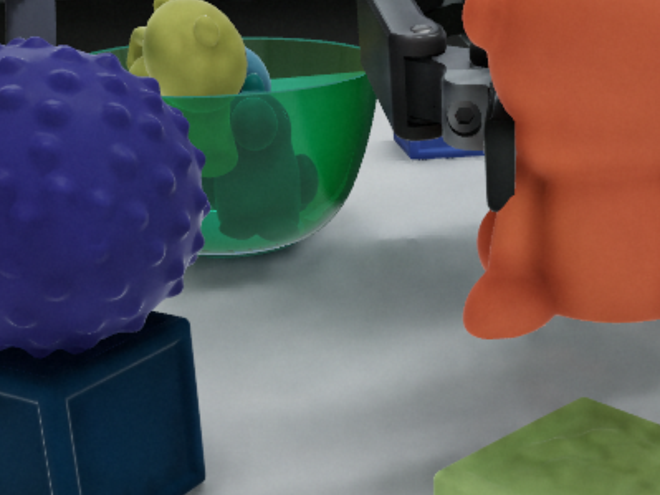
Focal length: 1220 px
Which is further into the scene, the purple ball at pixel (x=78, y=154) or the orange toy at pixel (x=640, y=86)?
The purple ball.
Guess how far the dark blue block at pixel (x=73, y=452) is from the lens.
Approximately 333mm.
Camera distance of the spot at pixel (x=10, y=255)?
Approximately 312mm.
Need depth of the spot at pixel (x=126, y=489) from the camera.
Approximately 353mm.
